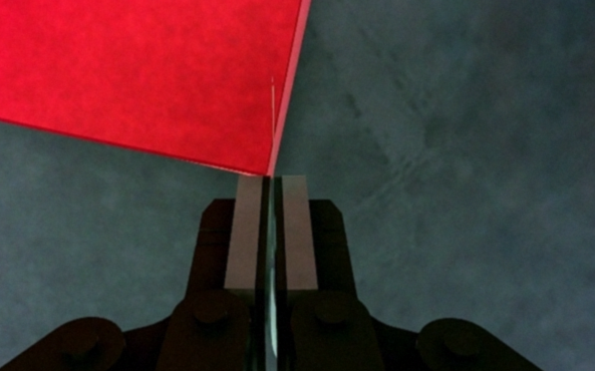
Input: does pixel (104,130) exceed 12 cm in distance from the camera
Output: Yes.
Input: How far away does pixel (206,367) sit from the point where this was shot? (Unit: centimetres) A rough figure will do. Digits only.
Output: 8
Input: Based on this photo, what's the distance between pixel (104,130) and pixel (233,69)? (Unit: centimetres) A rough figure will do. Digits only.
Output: 4
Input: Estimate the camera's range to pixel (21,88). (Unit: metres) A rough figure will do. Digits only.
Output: 0.15
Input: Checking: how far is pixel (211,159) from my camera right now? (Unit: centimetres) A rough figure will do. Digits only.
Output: 16
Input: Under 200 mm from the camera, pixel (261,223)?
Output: Yes.
